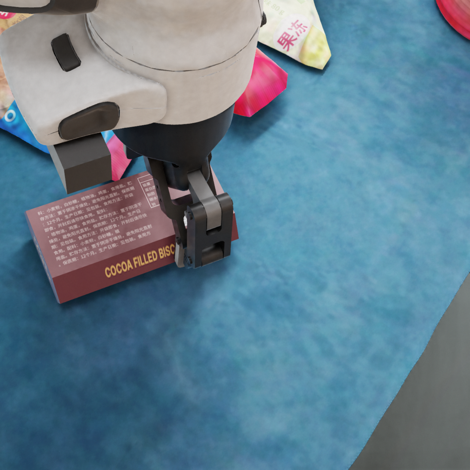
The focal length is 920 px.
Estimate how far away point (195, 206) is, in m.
0.523
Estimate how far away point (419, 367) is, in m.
1.433
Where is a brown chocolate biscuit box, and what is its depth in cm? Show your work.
Pixel: (66, 230)
Edges: (87, 190), (121, 281)
Apparent size = √((121 - 87)² + (281 - 190)²) = 97 px
Physical size ≈ 6.6 cm
Distance from the camera = focal length · physical size / apparent size = 920 · 6.6 / 97 = 62.6 cm
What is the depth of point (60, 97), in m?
0.447
